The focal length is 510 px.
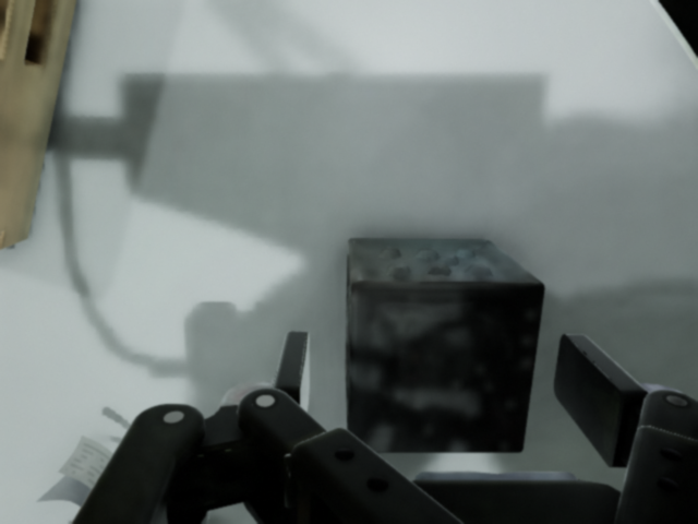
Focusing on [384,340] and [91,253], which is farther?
[91,253]

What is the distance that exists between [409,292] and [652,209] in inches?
4.45

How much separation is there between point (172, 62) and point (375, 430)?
139mm

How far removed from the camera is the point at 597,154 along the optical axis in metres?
0.186

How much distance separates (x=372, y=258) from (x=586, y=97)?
95 millimetres

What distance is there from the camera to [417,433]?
0.156m

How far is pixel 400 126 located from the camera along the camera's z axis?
182 mm

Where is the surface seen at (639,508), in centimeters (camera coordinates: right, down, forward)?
(4.4, 3.7, 7.7)

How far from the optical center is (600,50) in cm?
17.7

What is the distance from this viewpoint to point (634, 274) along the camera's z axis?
0.199 meters

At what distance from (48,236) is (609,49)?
8.32 inches

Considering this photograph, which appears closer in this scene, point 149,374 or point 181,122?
point 181,122

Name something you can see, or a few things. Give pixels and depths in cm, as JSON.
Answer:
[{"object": "dark grey block", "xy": [457, 350], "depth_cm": 14.7}]

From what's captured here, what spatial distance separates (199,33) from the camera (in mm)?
172

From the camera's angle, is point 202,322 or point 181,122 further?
point 202,322

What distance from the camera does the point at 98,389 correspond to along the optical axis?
0.208 m

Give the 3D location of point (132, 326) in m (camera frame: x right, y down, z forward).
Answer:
(-0.085, 0.025, 0.201)

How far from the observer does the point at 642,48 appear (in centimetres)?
17.7
